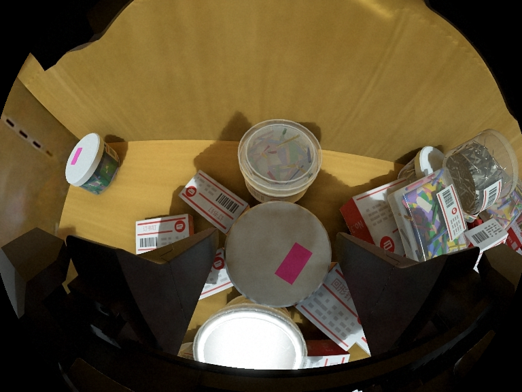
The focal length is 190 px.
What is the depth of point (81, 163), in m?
0.121
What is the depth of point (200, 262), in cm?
8.1
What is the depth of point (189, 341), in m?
0.110
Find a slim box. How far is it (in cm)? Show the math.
Location: (214, 202)
Endpoints: (202, 215), (225, 187)
Size in the image = √((225 - 202)² + (215 - 187)²) = 36 px
Physical size ≈ 2.8 cm
Distance = focal length · physical size / size in the image = 190 · 2.8 / 36 = 14.8 cm
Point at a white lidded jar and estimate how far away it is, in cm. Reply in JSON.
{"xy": [278, 239], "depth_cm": 9.7}
